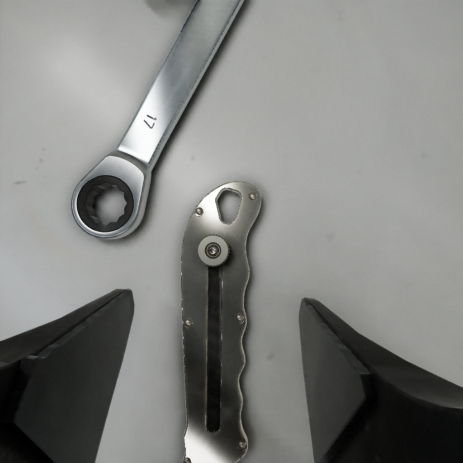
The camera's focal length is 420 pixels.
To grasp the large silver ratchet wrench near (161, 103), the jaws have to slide left.
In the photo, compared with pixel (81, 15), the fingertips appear lower.
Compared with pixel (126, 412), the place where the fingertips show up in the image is higher.
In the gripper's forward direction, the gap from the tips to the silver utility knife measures 0.022 m.
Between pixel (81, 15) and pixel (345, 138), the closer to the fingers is pixel (345, 138).
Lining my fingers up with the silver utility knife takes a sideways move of 0.005 m to the left.
